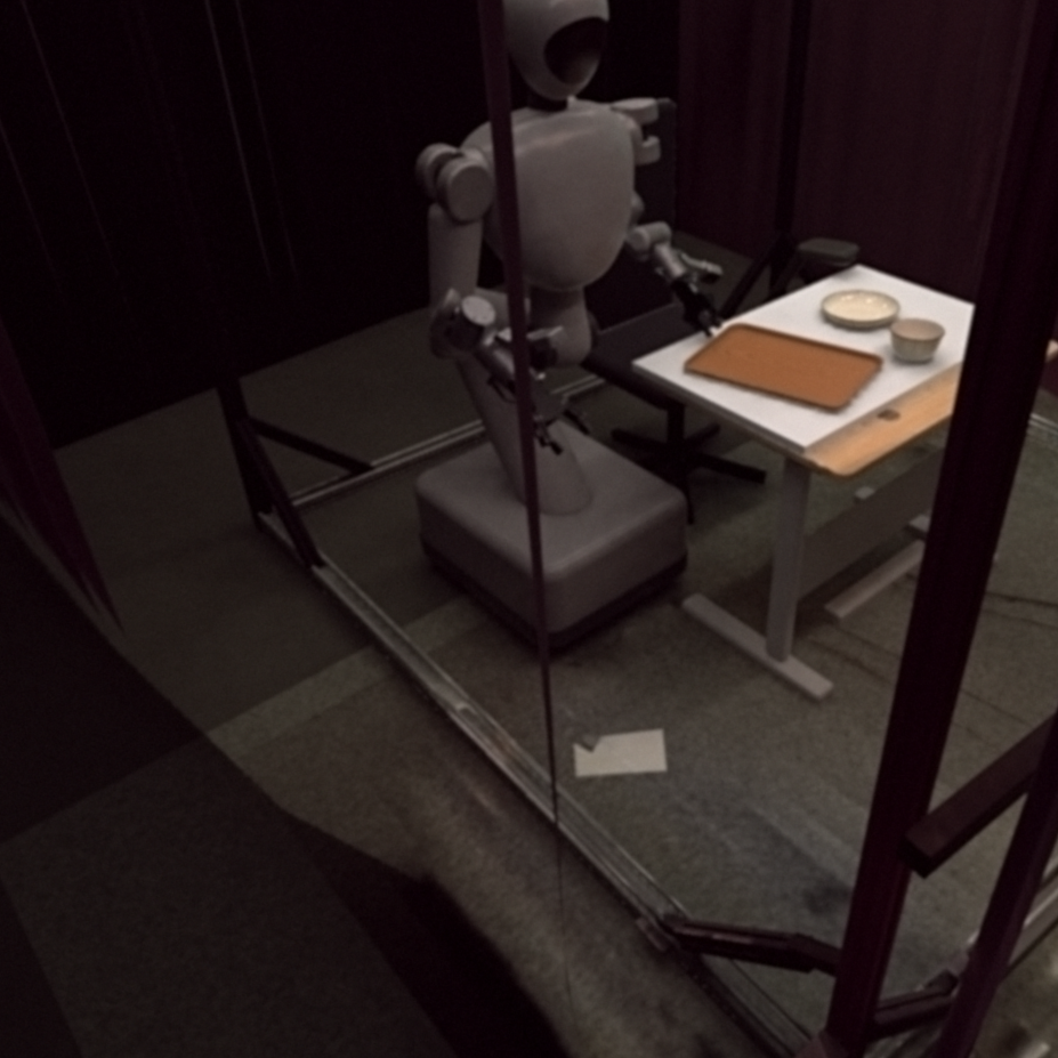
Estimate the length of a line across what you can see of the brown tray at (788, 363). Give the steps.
Actual size ≈ 37.1 cm
Opposite edges: (704, 346), (863, 385)
Size in pixels = √((863 - 704)² + (385 - 346)²) = 164 px
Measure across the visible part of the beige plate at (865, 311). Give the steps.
Actual size ≈ 18.2 cm
Opposite edges: (822, 308), (900, 308)
Size in pixels = 900 - 822 = 78 px
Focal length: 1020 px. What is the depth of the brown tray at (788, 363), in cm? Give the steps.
Depth = focal length · actual size / size in pixels = 1020 · 37.1 / 164 = 230.7 cm
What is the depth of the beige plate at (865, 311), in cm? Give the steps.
Depth = focal length · actual size / size in pixels = 1020 · 18.2 / 78 = 238.0 cm
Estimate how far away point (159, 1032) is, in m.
1.731
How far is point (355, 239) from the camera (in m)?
3.710
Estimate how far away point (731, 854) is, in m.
2.001
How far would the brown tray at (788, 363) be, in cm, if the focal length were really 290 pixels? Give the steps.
Depth = focal length · actual size / size in pixels = 290 · 37.1 / 164 = 65.6 cm
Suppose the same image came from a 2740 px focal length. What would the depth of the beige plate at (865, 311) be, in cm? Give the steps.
Depth = focal length · actual size / size in pixels = 2740 · 18.2 / 78 = 639.3 cm
